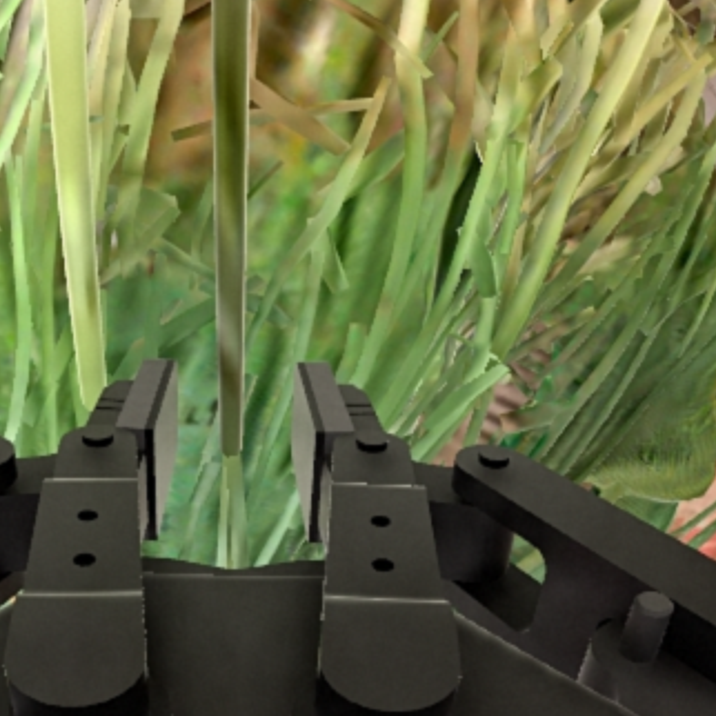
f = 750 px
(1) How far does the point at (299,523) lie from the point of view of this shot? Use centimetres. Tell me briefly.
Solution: The point at (299,523) sits 23.0 centimetres from the camera.
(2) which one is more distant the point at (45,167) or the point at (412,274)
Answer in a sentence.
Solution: Between the point at (45,167) and the point at (412,274), the one lying at greater depth is the point at (412,274).
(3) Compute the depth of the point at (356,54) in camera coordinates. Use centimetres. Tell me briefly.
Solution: The point at (356,54) sits 13.3 centimetres from the camera.
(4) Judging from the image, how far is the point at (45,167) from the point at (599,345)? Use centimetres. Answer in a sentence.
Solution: As the crow flies, the point at (45,167) to the point at (599,345) is 22.4 centimetres.
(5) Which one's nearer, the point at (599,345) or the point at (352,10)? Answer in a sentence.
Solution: Looking at the point at (599,345) and the point at (352,10), the camera sits closer to the point at (352,10).
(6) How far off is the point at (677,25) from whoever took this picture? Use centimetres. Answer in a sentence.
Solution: From the lens, the point at (677,25) is about 20.1 centimetres away.
